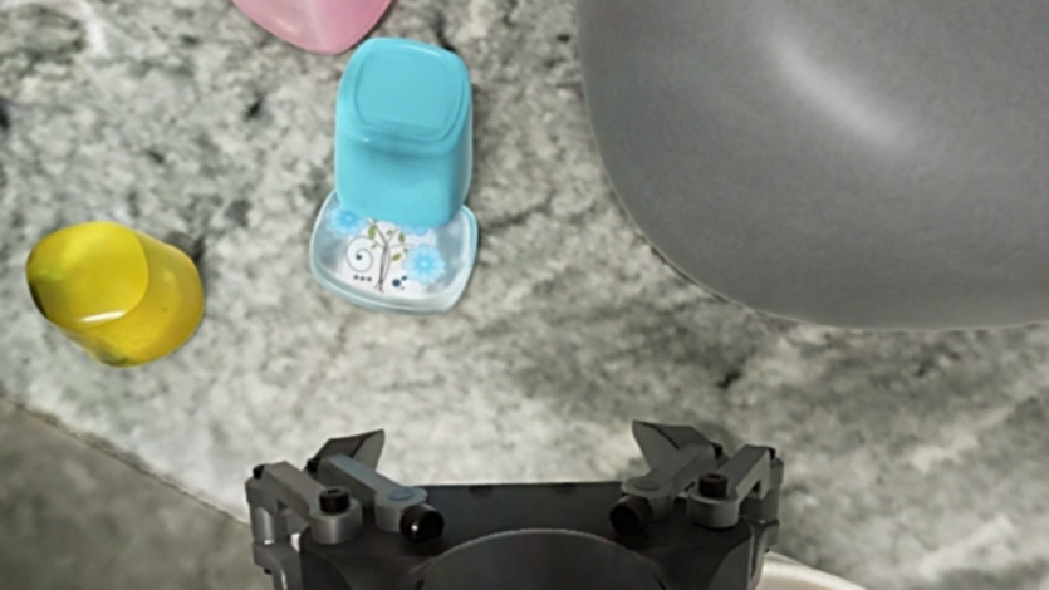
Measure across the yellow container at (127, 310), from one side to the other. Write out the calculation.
Real size ≈ 9.6 cm
Edges: (83, 350), (142, 232)
Size in pixels = √((142 - 83)² + (350 - 232)²) = 132 px
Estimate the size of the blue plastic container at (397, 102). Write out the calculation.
Real size ≈ 14.3 cm
Edges: (403, 38), (403, 224)
Size in pixels = 224 - 38 = 186 px
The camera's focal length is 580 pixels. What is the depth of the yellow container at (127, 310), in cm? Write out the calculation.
Depth = focal length · real size / size in pixels = 580 · 9.6 / 132 = 42.2 cm
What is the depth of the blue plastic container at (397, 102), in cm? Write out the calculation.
Depth = focal length · real size / size in pixels = 580 · 14.3 / 186 = 44.6 cm
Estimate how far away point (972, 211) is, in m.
0.316
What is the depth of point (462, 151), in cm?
45.2
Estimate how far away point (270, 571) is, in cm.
15.0
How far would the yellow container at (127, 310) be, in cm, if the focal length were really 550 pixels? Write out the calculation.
Depth = focal length · real size / size in pixels = 550 · 9.6 / 132 = 40.0 cm
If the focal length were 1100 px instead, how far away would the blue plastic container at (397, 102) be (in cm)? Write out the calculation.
Depth = focal length · real size / size in pixels = 1100 · 14.3 / 186 = 84.6 cm
